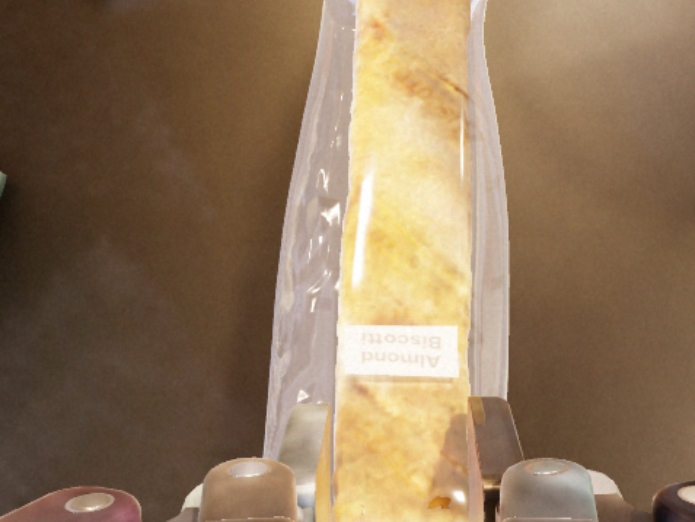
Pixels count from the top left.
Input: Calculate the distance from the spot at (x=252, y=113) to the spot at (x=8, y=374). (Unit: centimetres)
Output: Around 12.5 centimetres.
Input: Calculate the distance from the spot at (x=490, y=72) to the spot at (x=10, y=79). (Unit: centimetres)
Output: Around 18.5 centimetres.
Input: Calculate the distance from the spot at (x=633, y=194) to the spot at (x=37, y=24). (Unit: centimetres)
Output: Around 24.0 centimetres.
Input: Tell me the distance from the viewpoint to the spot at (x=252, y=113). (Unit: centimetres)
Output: Roughly 40.8 centimetres from the viewpoint.
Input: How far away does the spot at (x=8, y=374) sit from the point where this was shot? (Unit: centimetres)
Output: Somewhere near 39.1 centimetres.
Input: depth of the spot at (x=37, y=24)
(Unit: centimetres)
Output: I'd say 44.4 centimetres.
